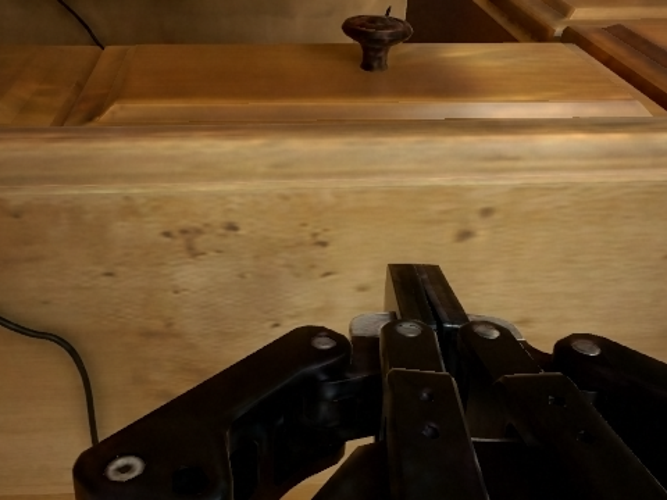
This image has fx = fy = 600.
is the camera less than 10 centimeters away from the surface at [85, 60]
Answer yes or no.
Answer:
no
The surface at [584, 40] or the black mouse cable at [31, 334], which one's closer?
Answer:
black mouse cable at [31, 334]
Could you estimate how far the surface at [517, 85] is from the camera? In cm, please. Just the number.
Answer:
26.9
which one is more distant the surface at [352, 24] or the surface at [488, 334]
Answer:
surface at [352, 24]
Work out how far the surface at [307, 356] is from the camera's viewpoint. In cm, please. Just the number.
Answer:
11.4
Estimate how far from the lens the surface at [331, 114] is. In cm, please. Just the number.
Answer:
24.4
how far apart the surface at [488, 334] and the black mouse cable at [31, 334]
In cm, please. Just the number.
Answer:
18.2
